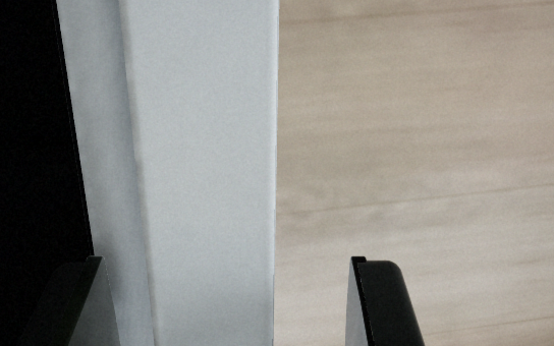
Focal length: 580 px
For this image, determine the depth of pixel (64, 71). No need to be exact.
=> 8 cm
For this image, determine the depth of pixel (271, 265). No need to be exact.
=> 7 cm
For this image, determine the depth of pixel (6, 260). No need to be exact.
=> 20 cm
For this image, determine the depth of pixel (198, 330). No need to be exact.
=> 7 cm
For this image, determine the depth of pixel (547, 288). No need to be exact.
=> 63 cm
For this image, determine the depth of pixel (533, 319). No need to be exact.
=> 65 cm
Is it more than 15 cm from the camera to pixel (257, 301)? Return a boolean.
=> False
What distance is there between pixel (6, 260) and pixel (198, 330)? No need to be exact.
=> 15 cm
